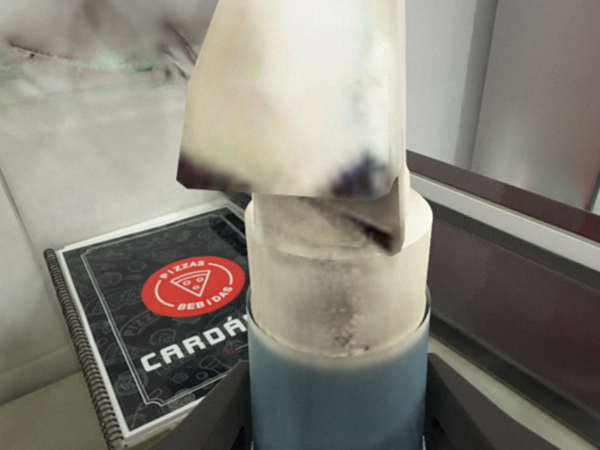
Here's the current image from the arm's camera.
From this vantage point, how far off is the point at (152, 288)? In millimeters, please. 469 millimeters.
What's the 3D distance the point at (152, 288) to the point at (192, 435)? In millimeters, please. 417 millimeters.
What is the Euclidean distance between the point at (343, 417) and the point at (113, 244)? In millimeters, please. 523 millimeters.
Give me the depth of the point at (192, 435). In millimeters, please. 75 millimeters.
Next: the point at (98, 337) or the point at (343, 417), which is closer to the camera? The point at (343, 417).
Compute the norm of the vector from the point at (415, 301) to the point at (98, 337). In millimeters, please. 395 millimeters.
